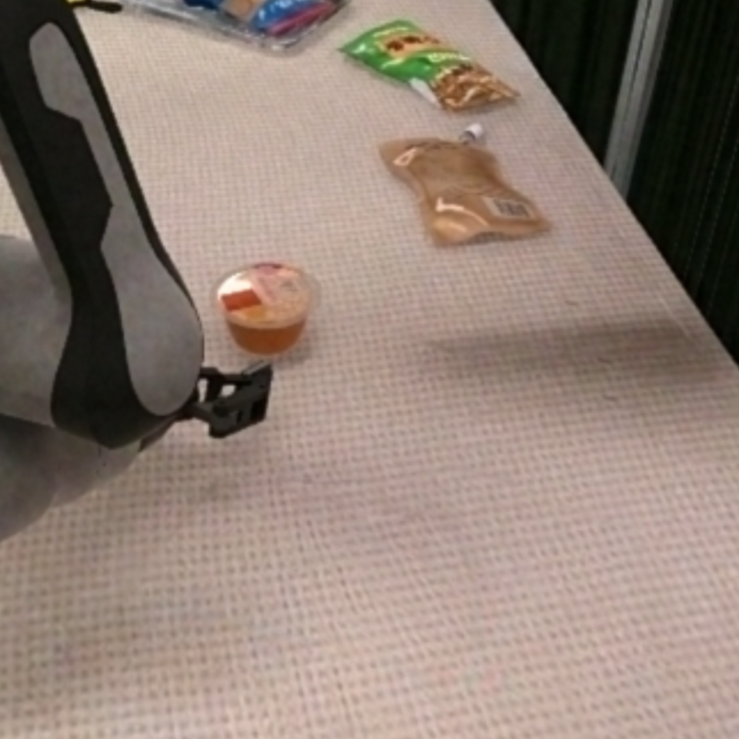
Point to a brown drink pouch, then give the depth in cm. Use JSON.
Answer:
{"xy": [441, 182], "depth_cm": 121.3}

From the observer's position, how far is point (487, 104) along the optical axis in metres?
1.361

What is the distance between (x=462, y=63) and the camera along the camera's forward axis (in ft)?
4.621

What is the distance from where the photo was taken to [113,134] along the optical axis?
2.012 ft

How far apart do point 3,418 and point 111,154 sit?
17.8cm

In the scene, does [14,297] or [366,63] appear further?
[366,63]

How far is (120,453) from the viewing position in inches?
30.94

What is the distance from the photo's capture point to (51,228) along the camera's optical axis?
0.594m

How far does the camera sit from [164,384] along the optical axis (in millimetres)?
650

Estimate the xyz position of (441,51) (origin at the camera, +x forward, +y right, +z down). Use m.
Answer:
(1.419, 0.080, -0.354)

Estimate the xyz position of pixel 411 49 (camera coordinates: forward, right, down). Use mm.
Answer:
(1407, 47, -353)

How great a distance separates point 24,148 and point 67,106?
0.028m

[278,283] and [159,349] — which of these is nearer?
[159,349]

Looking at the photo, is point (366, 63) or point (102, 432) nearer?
point (102, 432)

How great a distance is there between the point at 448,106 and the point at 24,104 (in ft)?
2.769

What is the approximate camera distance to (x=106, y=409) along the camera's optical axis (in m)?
0.636

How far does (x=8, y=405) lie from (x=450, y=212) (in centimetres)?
59.7

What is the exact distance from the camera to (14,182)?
1.921 feet

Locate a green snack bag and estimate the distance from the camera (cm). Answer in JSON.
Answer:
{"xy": [423, 67], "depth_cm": 139.1}
